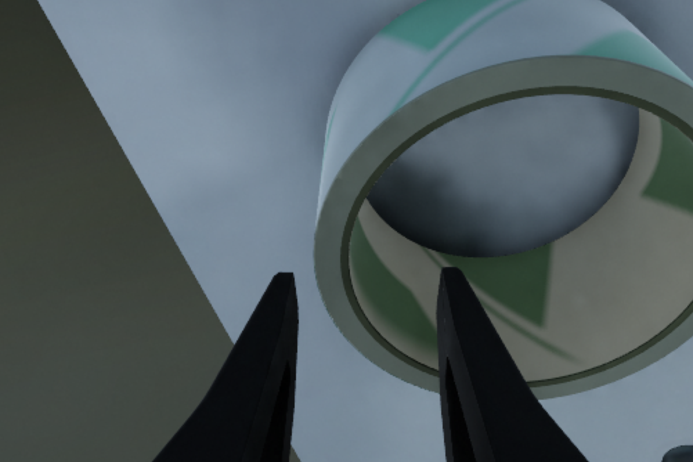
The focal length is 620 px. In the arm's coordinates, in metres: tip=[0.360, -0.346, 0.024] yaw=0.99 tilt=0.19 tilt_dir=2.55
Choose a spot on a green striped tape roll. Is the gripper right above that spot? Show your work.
Green striped tape roll: pixel (685, 156)
Where the gripper would land: (366, 134)
Gap right in the picture ≈ 0.069 m
Gap up in the picture ≈ 0.011 m (measured parallel to the ground, though from here the point appears below the landing spot)
Picture right, in the arm's axes = (cos(yaw), sin(yaw)) = (cos(0.99), sin(0.99)) = (0.549, 0.836)
Picture up, in the arm's axes = (-sin(yaw), cos(yaw)) = (-0.836, 0.549)
Move = gap right · picture right + gap up · picture up = 0.069 · (0.549, 0.836) + 0.011 · (-0.836, 0.549) = (0.029, 0.064) m
Goal = tip + move = (0.360, -0.346) + (0.029, 0.064) = (0.389, -0.282) m
Distance to move = √(0.029² + 0.064²) = 0.070 m
Lined up (within 0.02 m)? 0.070 ≥ 0.02, so no
